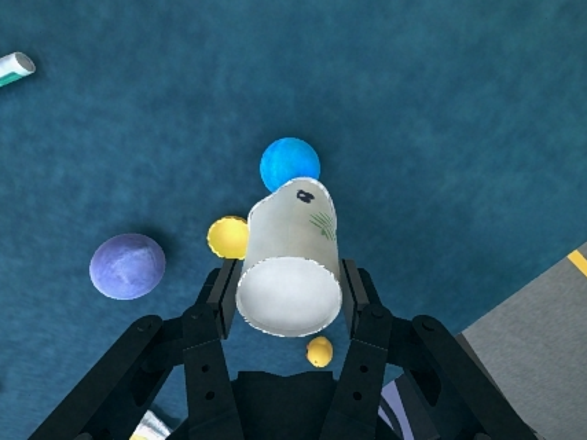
Out of the purple ball at pixel (142,257) and the white paper cup at pixel (271,293), which one is the farther away? purple ball
Say the depth of the small yellow duck at pixel (319,354). Measure in inches. Number only. 13.0
The surface at (443,376) or the surface at (364,282), farther from camera? surface at (364,282)
